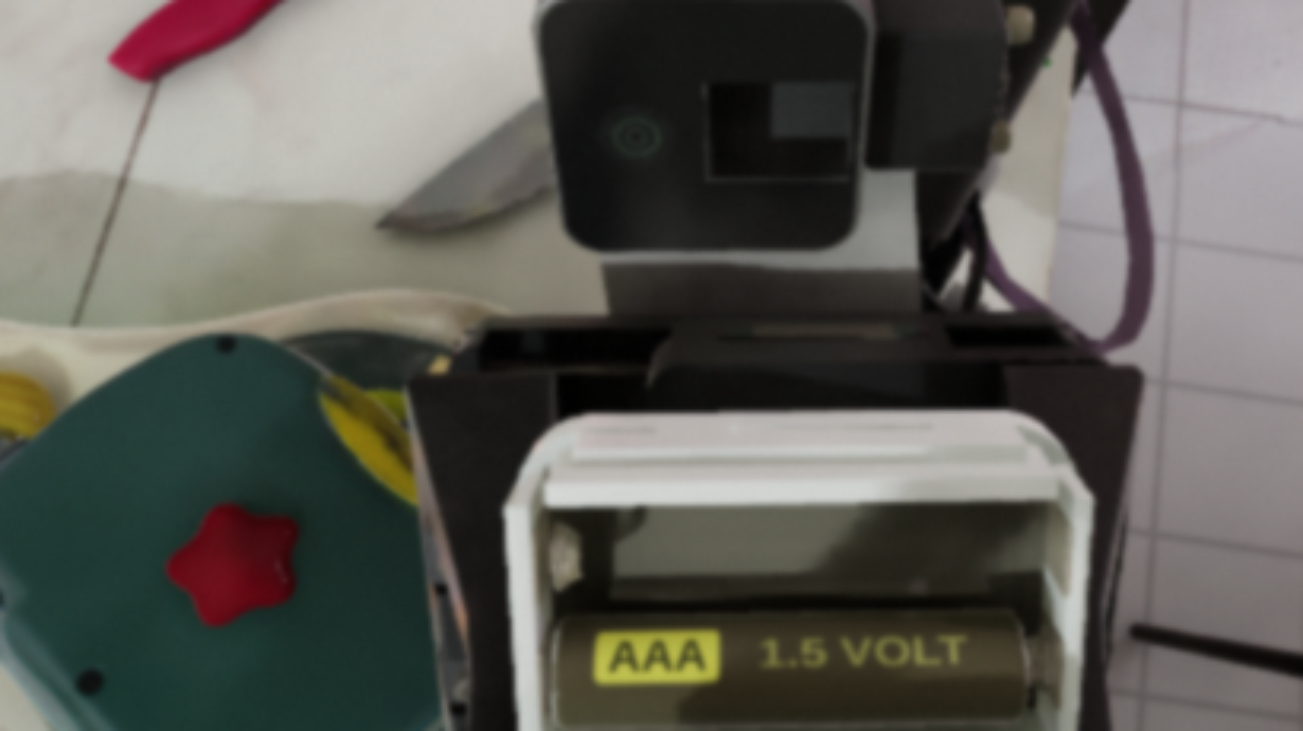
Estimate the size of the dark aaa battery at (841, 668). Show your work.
Physical size ≈ 4.3 cm
Edge pixels: (547, 673), (1026, 666)
Size in pixels = √((1026 − 547)² + (673 − 666)²) = 479 px
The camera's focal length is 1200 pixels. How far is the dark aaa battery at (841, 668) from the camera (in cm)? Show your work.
Distance from the camera = focal length × physical size ÷ size in pixels = 1200 × 4.3 ÷ 479 = 10.8 cm
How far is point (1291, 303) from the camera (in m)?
1.679
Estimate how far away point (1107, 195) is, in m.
1.709
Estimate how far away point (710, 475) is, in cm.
10.5
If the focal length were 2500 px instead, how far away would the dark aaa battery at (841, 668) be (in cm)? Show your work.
Distance from the camera = focal length × physical size ÷ size in pixels = 2500 × 4.3 ÷ 479 = 22.4 cm
